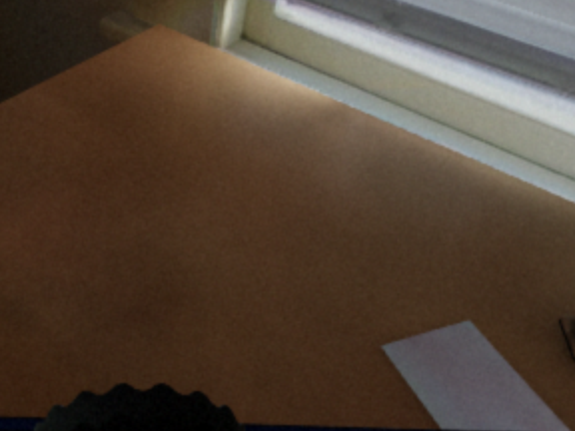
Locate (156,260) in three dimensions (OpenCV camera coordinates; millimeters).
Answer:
(-98, 33, 500)

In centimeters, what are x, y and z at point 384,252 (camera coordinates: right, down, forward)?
(6.8, 2.8, 55.0)

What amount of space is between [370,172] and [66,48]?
1.843ft

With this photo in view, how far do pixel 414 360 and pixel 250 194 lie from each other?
0.19 meters

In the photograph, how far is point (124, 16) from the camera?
2.798 ft

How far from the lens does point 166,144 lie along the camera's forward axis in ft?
2.00

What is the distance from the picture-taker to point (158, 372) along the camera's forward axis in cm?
42.6

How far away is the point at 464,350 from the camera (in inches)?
19.21

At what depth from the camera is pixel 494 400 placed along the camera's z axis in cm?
46.1

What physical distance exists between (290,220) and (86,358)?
0.679 ft

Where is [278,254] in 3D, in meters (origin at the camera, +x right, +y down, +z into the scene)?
(-0.010, 0.029, 0.528)

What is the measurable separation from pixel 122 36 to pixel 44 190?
0.36m

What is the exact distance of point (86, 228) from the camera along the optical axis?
51.1 cm

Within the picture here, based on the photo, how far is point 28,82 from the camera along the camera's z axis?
106.6 cm

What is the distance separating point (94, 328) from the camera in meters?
0.44

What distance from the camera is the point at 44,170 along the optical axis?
555mm
